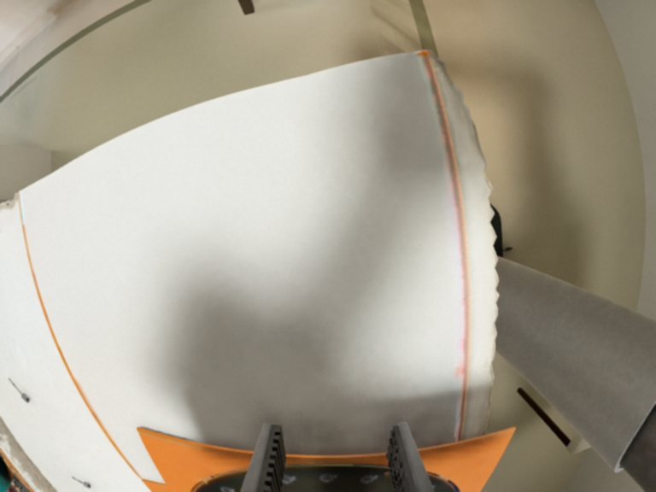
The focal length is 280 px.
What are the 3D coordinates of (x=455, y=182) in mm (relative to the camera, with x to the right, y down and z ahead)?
(45, -22, 90)

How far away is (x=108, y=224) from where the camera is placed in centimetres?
9.1

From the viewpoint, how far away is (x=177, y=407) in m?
0.10

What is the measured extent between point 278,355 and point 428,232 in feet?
0.23

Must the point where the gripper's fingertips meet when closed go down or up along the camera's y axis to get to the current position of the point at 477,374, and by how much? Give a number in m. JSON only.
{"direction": "up", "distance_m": 0.026}

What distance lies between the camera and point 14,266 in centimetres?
9.3

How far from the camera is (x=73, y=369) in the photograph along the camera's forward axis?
0.10 metres

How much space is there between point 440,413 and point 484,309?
0.05m

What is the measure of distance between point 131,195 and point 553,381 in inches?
17.70

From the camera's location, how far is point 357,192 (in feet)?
0.30

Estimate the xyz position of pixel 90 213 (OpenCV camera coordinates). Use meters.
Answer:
(-0.100, -0.014, 0.090)

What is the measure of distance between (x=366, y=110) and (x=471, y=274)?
69 mm

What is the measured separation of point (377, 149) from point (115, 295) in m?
0.12

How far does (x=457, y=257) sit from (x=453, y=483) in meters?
0.15

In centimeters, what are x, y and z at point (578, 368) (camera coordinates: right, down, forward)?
(29.7, 14.5, 21.9)

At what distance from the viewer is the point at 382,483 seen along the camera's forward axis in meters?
0.11

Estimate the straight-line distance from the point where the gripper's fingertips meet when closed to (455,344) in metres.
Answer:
0.07

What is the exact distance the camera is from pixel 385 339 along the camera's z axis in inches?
3.91

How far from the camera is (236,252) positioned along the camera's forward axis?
9.3 centimetres

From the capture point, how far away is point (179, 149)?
0.285 feet

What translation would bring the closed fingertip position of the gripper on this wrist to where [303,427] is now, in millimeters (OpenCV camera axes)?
(-14, -3, 8)

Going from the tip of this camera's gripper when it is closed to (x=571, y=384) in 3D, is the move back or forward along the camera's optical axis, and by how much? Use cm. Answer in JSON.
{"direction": "forward", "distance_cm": 12.4}
